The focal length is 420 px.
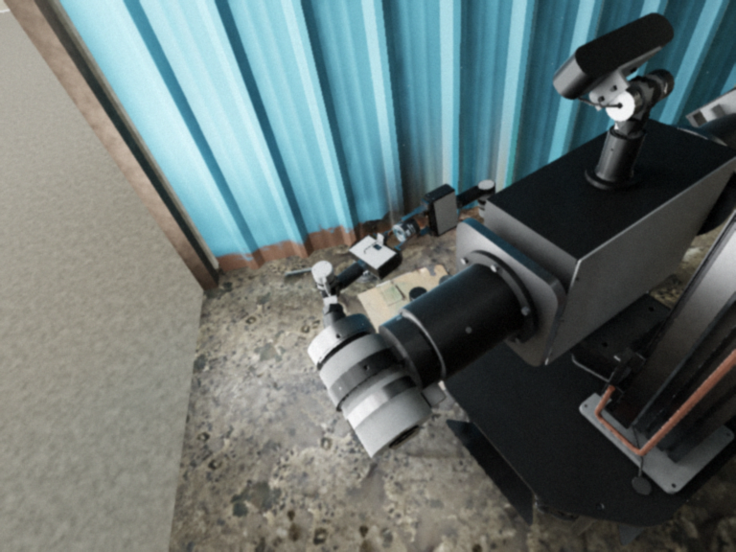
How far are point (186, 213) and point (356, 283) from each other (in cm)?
68.3

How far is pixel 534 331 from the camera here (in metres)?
0.574

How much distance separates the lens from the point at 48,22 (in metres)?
0.964

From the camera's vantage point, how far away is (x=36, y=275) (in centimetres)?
192.2

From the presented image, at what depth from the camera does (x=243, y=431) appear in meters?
1.239

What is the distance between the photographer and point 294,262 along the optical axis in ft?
5.558

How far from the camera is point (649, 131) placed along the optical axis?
2.135 ft

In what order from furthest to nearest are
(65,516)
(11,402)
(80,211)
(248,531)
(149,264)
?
(80,211), (149,264), (11,402), (65,516), (248,531)

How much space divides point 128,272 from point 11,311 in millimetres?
505

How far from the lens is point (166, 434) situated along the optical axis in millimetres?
1293

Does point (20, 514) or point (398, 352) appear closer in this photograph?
point (398, 352)

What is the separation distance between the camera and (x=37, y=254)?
2032 millimetres

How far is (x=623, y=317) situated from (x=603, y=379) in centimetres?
11.4

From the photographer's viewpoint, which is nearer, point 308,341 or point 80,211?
point 308,341

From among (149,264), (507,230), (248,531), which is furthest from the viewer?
(149,264)

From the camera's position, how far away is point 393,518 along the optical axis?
1.028 m

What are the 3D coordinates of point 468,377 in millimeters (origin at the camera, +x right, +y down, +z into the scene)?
(216, 218, 896)

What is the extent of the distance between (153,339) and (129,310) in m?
0.227

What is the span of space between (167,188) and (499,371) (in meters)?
1.227

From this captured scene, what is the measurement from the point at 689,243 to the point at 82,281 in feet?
7.030

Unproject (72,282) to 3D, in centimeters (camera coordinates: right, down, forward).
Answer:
(-131.8, 2.8, 185.2)

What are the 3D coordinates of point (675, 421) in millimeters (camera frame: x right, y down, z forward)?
(437, 207, 591)

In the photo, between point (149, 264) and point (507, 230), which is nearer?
point (507, 230)
